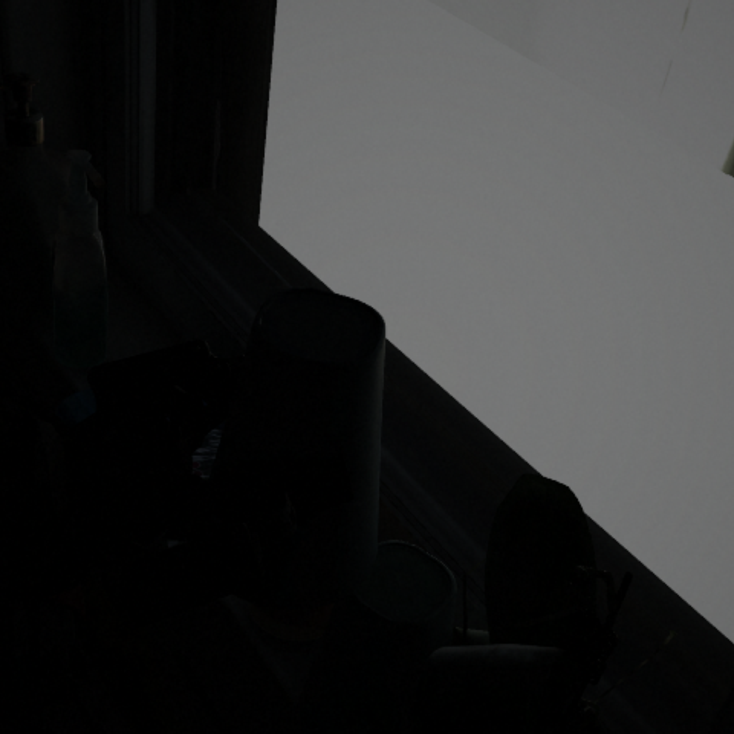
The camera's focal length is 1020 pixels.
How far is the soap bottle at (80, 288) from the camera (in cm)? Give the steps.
Actual size ≈ 10.6 cm
Endpoints: (80, 237), (80, 366)
Size in pixels = 366 − 237 = 129 px
Distance from the camera = focal length × actual size / size in pixels = 1020 × 10.6 / 129 = 83.8 cm
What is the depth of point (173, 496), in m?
0.417
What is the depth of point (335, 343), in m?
0.418
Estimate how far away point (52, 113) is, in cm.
87.2
